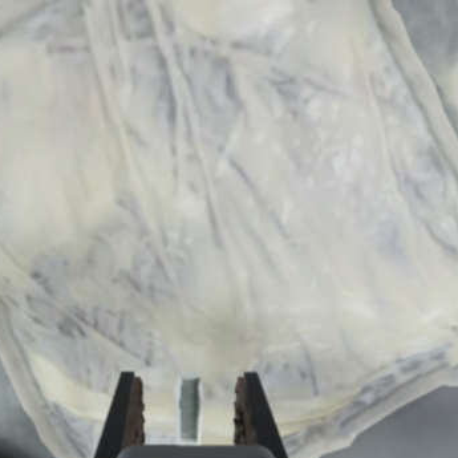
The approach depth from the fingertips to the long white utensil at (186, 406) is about 12 mm.
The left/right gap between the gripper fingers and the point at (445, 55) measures 140 mm to the right.
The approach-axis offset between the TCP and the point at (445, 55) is 160 mm.
